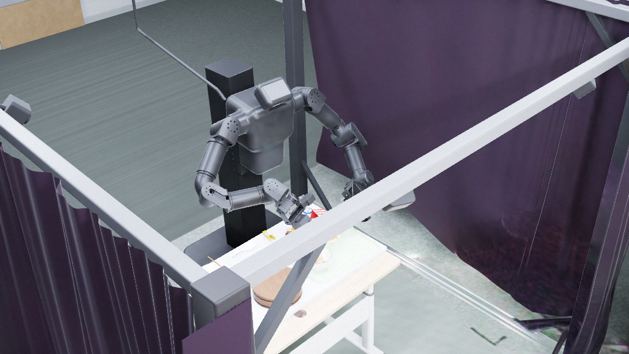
Prompt: what depth is the surface at (260,98) at
I need it in meters.
Response: 3.10 metres

Prompt: Can you tell how far the surface at (78,193) is from the camera (meters)?
Response: 1.76 metres

Prompt: I need to know: is the white tabletop at (318,288) over 6 metres from the camera? (yes/no)
Response: No

Prompt: dist the white tabletop at (318,288) to the surface at (157,241) (meters)?
Response: 1.61 metres

Prompt: Need depth of the surface at (365,180) from the camera. I need it in meters.
Response: 3.40 metres

